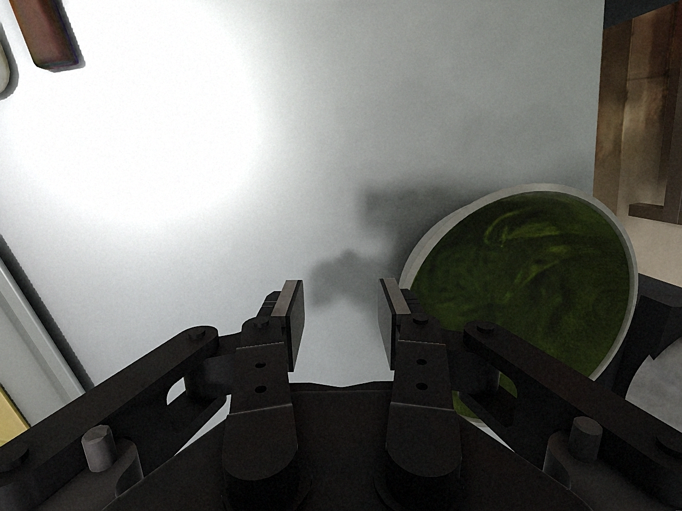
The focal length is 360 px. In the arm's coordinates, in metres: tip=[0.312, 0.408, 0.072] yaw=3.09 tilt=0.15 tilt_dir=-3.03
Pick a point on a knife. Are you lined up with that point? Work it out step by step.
Knife: at (53, 35)
Going straight down, the gripper lands at: (316, 241)
Offset right in the picture ~ -0.141 m
Offset up in the picture ~ 0.127 m
Picture right, in the arm's axes = (cos(yaw), sin(yaw)) = (cos(3.09), sin(3.09)) = (-0.999, 0.052)
Picture up, in the arm's axes = (-sin(yaw), cos(yaw)) = (-0.052, -0.999)
Move = offset right * picture right + offset up * picture up = -0.141 * (-0.999, 0.052) + 0.127 * (-0.052, -0.999) = (0.134, -0.134) m
New position = tip + move = (0.312, 0.408) + (0.134, -0.134) = (0.446, 0.274) m
Distance to move = sqrt(0.134**2 + (-0.134)**2) = 0.190 m
Lined up (within 0.02 m)? 0.190 >= 0.02, so no
